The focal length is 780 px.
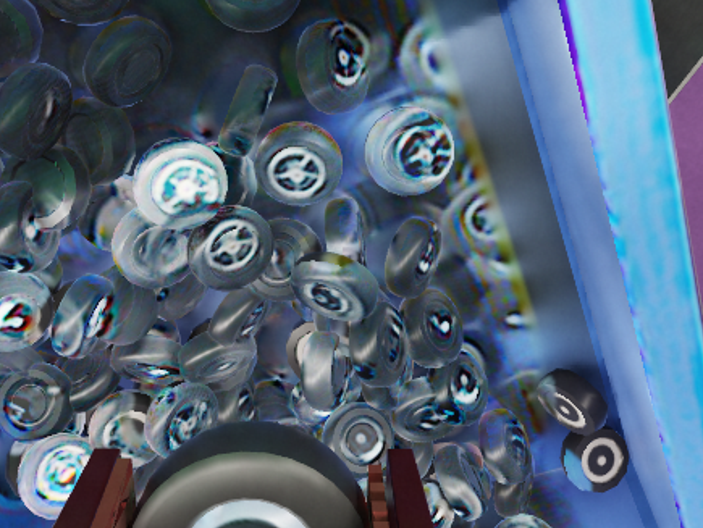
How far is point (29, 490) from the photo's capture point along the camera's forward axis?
1.063ft

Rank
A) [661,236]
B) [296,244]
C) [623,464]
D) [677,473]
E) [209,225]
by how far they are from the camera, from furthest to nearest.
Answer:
[623,464], [296,244], [209,225], [677,473], [661,236]

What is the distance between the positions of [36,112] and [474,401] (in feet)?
0.758

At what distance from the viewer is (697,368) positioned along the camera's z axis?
0.773 ft

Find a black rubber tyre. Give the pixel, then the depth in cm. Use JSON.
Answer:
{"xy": [320, 478], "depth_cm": 11.1}

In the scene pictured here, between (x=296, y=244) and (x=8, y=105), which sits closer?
(x=8, y=105)

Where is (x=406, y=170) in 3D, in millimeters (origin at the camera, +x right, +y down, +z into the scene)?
(21, -36, 299)

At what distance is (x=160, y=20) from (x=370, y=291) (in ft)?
0.416

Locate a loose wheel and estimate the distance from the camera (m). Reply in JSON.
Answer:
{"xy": [303, 152], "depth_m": 0.297}

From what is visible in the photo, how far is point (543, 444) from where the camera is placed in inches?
16.63

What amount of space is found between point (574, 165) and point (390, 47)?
0.285 ft

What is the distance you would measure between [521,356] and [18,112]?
251 millimetres

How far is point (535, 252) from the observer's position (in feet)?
1.131

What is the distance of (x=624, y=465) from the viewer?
399mm

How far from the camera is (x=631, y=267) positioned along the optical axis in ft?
0.695

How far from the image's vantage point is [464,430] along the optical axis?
41.4 centimetres

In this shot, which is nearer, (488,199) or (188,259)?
(188,259)

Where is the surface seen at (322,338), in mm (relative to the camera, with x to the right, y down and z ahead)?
(-12, 31, 326)

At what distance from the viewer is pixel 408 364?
37.3 centimetres
